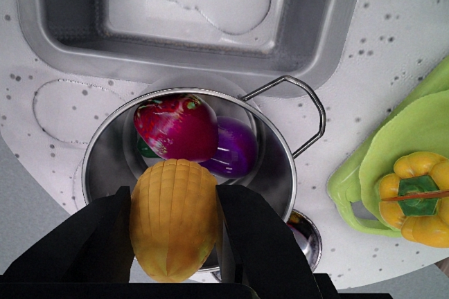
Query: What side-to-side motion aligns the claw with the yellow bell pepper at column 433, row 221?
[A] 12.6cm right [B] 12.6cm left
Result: A
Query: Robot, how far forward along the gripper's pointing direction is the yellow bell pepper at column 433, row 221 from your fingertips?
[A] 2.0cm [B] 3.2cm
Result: B
